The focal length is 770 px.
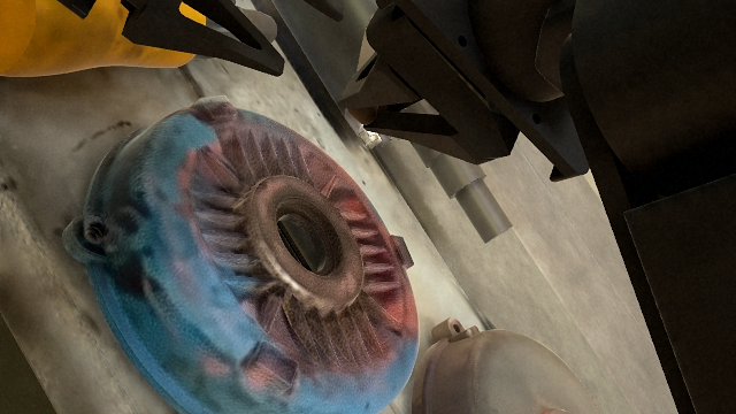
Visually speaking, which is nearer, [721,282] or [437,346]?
[721,282]

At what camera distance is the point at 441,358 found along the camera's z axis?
573 mm

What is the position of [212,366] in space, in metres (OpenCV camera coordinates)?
(-0.078, 0.080, 0.388)

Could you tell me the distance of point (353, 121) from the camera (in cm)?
67.6

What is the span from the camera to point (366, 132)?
66.9cm

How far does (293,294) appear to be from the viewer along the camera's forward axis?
43.6 centimetres

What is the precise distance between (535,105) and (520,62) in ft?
0.079

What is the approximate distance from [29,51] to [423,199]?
16.54 inches

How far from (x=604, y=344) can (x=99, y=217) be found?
2.114ft

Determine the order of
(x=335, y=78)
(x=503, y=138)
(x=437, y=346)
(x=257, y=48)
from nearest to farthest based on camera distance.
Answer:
(x=503, y=138) → (x=257, y=48) → (x=437, y=346) → (x=335, y=78)

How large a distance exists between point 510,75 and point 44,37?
0.876 feet

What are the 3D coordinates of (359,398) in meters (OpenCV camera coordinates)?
(-0.005, 0.107, 0.433)

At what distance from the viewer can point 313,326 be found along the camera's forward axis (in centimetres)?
44.3

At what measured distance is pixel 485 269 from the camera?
764 mm

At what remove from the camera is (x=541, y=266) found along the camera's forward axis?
2.865ft

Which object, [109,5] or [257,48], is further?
[109,5]

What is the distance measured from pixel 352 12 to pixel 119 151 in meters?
0.265

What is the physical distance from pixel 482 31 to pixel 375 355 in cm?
25.6

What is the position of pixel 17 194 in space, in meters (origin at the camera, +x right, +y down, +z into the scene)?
(-0.184, -0.006, 0.405)

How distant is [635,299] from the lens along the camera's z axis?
3.459 ft

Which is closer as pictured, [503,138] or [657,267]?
[657,267]

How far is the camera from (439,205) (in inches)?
30.22

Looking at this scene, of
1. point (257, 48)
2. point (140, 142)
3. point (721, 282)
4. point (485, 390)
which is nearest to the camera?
point (721, 282)
